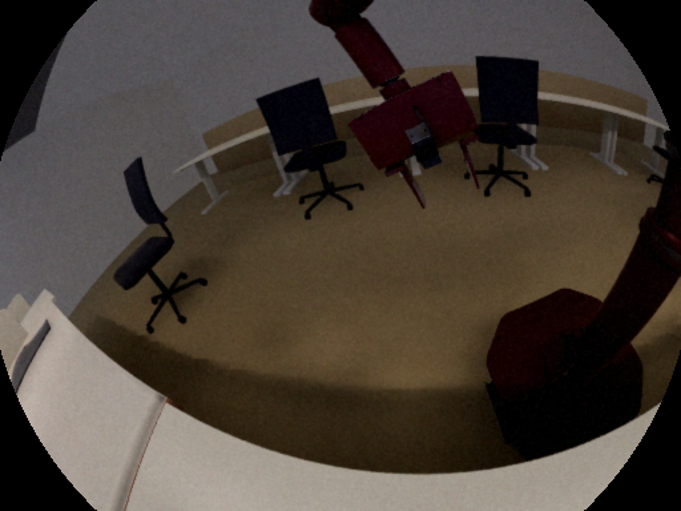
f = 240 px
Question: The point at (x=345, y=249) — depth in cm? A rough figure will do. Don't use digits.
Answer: One hundred fifty-two centimetres

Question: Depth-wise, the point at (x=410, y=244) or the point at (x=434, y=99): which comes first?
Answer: The point at (x=434, y=99)

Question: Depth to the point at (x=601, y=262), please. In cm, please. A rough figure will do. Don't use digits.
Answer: Eighty-one centimetres

